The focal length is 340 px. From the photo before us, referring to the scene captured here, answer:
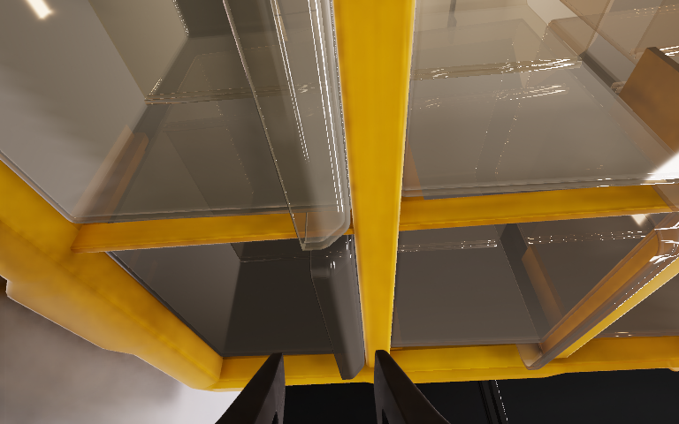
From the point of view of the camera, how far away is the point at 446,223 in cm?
9.4

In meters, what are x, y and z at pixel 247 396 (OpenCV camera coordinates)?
(-0.020, 0.040, 0.074)

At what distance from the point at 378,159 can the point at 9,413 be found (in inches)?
5.24

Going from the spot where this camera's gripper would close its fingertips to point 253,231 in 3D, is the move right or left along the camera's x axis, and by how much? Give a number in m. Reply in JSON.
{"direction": "left", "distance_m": 0.021}

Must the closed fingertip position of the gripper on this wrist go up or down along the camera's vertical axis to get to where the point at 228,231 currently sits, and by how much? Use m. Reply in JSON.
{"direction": "up", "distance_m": 0.040}

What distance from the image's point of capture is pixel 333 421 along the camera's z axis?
1.115m

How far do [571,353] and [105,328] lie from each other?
21.4 cm

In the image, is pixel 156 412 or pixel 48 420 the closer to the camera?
pixel 48 420

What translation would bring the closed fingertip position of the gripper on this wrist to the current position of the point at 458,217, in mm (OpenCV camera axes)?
(35, -44, -8)

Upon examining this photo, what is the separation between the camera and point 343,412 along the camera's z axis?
113.2 cm

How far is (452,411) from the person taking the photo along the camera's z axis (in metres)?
1.095

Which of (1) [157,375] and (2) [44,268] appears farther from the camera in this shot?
(1) [157,375]

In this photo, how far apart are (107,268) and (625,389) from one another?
58.34 inches

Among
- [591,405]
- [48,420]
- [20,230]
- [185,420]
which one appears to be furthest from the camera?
[591,405]

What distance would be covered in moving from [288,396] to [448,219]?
127.1 cm

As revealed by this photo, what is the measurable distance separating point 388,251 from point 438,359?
0.118 metres

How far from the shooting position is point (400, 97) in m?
0.062

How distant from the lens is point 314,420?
3.694 feet

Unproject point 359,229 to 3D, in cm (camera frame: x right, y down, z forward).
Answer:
(0.5, 0.5, 9.2)

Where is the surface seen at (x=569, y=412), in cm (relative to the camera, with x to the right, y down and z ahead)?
(71.1, 62.1, 106.1)

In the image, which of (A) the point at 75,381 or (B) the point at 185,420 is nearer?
(A) the point at 75,381

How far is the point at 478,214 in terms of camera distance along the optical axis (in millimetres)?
94

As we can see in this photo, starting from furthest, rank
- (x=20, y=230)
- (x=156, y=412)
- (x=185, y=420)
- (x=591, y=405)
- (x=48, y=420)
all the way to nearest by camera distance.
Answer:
(x=591, y=405)
(x=185, y=420)
(x=156, y=412)
(x=48, y=420)
(x=20, y=230)

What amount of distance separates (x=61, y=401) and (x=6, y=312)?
40 millimetres

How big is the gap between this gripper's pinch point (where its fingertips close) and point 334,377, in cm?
9.7

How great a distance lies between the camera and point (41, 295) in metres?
0.103

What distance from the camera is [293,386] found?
46.47 inches
